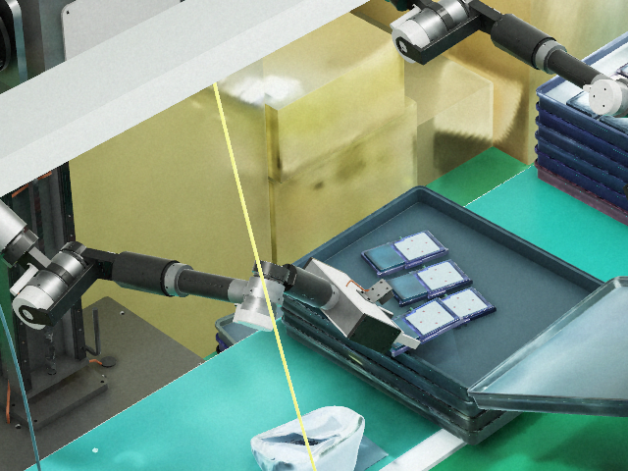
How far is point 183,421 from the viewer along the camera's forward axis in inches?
173.76

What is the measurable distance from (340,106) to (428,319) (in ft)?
4.633

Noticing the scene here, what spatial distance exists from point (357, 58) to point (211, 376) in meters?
1.361

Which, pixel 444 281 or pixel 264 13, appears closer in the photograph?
pixel 264 13

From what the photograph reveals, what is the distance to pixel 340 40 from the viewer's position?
576.9cm

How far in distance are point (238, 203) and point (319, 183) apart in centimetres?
22.4

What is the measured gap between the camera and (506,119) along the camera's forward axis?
6.235m

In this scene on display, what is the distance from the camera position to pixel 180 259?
558.0 centimetres

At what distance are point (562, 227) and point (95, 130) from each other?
2.219m

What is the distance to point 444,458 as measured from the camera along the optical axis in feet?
14.237

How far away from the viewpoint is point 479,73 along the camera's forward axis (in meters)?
6.236

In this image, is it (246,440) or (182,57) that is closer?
(182,57)

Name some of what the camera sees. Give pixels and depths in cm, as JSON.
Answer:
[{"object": "dark blue tray", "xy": [555, 134], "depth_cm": 479.5}, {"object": "housing", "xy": [423, 323], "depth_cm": 434.5}]

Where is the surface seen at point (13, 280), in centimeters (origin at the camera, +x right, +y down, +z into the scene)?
(-49.5, 7.3, 488.0)

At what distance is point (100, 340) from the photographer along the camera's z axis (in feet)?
17.134

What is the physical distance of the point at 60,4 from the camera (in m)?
4.313

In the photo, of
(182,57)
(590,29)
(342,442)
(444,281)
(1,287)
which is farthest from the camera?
(590,29)

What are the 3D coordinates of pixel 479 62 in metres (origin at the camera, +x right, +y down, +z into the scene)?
(0.347, -0.364, 6.220)
